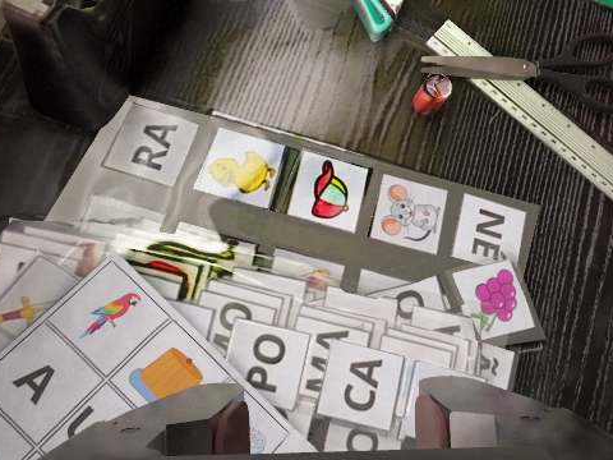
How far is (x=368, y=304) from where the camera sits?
0.376 m

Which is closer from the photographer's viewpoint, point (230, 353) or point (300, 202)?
point (230, 353)

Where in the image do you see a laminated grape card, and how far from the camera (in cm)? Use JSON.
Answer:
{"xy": [498, 279], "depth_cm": 39.2}

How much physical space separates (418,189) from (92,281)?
0.227 metres

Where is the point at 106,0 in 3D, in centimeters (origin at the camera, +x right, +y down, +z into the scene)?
(-11.7, -13.5, 33.7)

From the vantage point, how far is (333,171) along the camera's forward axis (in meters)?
0.401

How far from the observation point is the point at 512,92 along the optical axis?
0.434 metres

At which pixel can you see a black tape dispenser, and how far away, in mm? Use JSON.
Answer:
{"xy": [91, 83], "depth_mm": 348}

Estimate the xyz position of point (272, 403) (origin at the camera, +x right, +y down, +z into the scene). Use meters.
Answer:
(-0.021, 0.109, 0.356)

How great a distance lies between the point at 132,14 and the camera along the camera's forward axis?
36.3 cm

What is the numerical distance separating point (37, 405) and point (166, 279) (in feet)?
0.333

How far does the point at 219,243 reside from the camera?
14.72 inches

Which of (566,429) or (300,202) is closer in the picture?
(566,429)

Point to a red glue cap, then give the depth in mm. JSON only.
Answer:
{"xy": [427, 101], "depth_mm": 402}

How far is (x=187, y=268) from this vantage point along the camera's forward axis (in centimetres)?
36.7

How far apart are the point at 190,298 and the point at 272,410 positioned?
0.286ft

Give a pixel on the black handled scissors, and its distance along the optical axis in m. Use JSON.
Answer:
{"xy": [475, 64], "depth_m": 0.431}

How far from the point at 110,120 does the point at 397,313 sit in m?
0.233

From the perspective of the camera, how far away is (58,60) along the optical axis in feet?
1.047

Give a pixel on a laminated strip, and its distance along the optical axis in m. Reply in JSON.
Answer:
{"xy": [373, 212], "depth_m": 0.397}

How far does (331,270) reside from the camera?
383 mm

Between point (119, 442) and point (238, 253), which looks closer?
point (119, 442)
